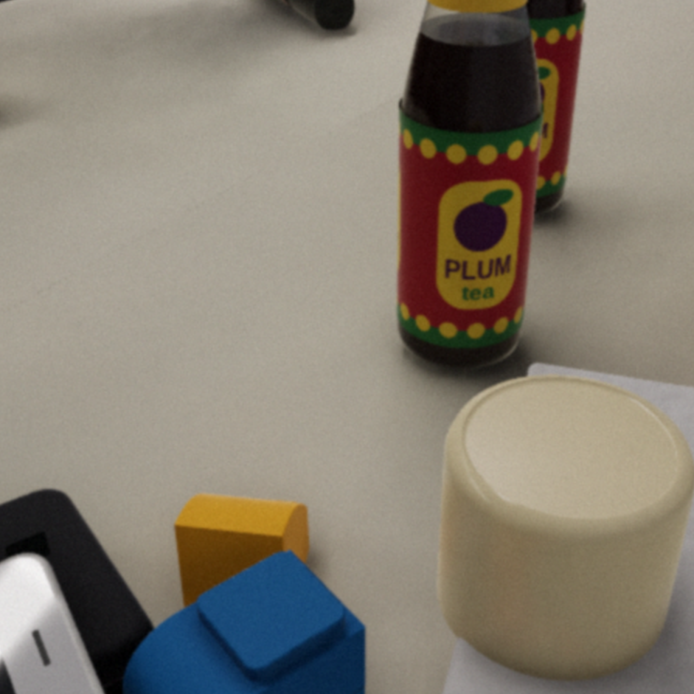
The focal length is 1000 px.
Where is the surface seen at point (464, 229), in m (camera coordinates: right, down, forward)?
(0.043, -0.043, 0.358)

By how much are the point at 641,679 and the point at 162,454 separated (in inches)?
7.65

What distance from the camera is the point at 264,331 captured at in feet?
1.394

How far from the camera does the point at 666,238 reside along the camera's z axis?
0.487 metres

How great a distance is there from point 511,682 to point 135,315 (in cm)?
26.4

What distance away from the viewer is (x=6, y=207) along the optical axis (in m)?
0.526

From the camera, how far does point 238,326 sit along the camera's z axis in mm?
428

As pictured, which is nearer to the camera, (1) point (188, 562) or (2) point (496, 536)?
(2) point (496, 536)

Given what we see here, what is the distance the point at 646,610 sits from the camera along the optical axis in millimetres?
217

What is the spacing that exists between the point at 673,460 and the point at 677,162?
386 millimetres

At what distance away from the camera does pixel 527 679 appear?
224 mm

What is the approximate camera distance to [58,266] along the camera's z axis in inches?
18.65

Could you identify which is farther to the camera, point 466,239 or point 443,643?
point 466,239

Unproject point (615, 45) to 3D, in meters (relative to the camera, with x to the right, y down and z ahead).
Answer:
(0.199, -0.223, 0.731)

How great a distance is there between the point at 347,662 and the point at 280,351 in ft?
0.604

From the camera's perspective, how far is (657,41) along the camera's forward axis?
739 mm

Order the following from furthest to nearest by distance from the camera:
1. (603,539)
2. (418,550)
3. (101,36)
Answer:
(101,36) > (418,550) > (603,539)
